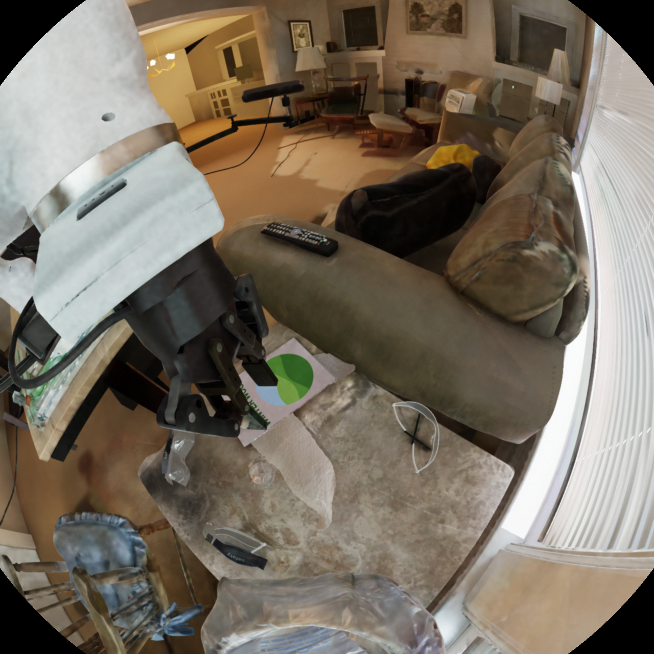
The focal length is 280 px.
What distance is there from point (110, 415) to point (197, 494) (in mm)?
1167

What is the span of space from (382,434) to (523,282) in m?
0.373

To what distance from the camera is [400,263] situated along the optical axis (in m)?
0.562

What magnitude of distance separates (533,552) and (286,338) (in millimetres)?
693

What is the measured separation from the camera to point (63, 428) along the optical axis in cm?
42.2

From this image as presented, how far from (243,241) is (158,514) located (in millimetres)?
1177

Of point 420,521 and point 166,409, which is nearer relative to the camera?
point 166,409

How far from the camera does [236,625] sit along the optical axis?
155mm

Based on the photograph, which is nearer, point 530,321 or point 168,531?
point 530,321

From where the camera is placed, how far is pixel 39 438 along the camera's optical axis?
0.386m

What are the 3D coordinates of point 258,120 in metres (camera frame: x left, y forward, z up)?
(0.223, 0.717, 0.670)

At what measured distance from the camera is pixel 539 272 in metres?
0.328

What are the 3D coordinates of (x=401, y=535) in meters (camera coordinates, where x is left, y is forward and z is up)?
(-0.133, 0.391, -0.371)

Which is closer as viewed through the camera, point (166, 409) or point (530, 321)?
point (166, 409)

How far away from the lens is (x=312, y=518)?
0.428 meters

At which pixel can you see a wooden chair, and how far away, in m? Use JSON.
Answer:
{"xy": [154, 575], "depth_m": 0.440}

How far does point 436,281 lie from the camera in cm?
52.3

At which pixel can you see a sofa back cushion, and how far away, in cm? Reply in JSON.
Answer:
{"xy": [528, 235], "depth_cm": 33.8}

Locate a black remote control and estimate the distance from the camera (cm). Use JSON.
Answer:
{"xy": [279, 229], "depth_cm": 63.2}

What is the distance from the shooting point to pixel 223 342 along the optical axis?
0.604 feet
